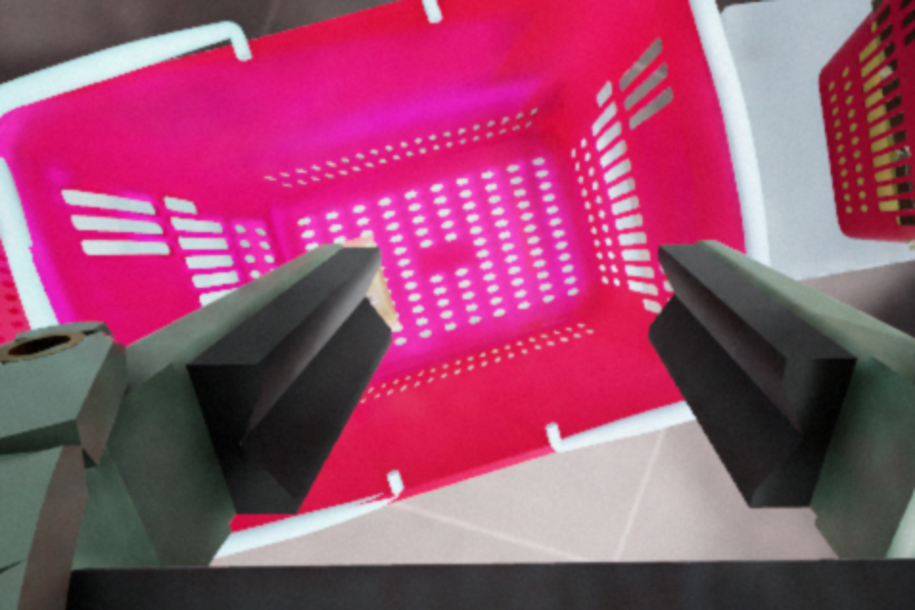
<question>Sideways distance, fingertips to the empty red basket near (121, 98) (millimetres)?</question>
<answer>Left 198 millimetres</answer>
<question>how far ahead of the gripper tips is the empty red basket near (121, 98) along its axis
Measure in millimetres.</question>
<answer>Approximately 161 millimetres</answer>
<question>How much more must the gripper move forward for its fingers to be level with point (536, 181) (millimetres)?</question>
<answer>Approximately 359 millimetres</answer>
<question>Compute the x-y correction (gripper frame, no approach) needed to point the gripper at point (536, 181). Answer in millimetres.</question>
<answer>Right 18 millimetres; down 20 millimetres</answer>
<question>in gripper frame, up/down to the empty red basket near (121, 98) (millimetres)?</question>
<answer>Up 43 millimetres</answer>
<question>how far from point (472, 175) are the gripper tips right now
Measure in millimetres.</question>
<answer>Approximately 357 millimetres</answer>
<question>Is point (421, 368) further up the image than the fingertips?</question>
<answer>No</answer>
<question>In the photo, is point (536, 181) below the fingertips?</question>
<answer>No</answer>
